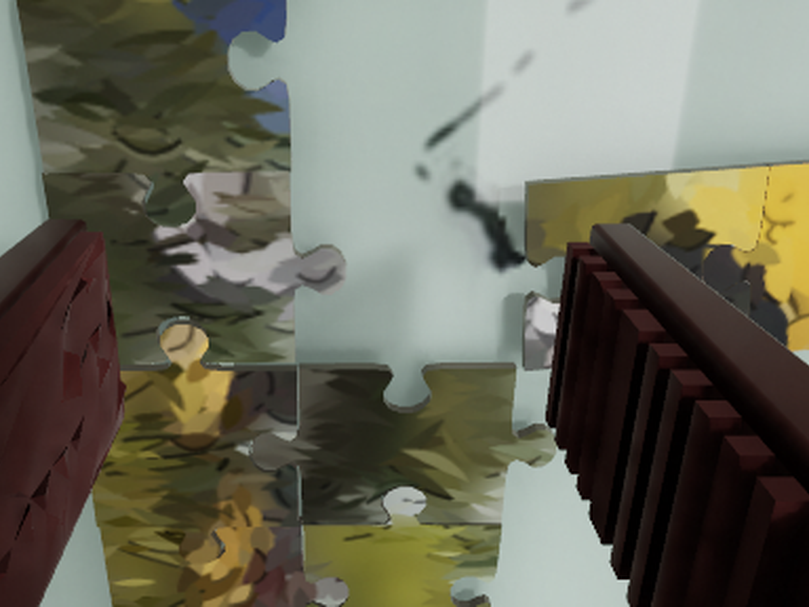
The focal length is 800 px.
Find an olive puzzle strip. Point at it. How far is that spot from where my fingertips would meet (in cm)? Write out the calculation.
Where the fingertips would meet: at (340, 327), depth ≈ 8.2 cm
Olive puzzle strip: at (95, 66), depth ≈ 9.6 cm
Forward = object depth - fingertip depth = 9.6 - 8.2 = 1.4 cm
Right of the fingertips ≈ -3.0 cm
Down from the fingertips ≈ -3.1 cm
Distance = sqrt(forward^2 + right^2 + down^2) = sqrt(1.4^2 + (-3.0)^2 + (-3.1)^2) = 4.5 cm
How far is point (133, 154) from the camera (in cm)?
10.1
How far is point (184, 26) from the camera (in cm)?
9.5
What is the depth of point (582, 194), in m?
0.105
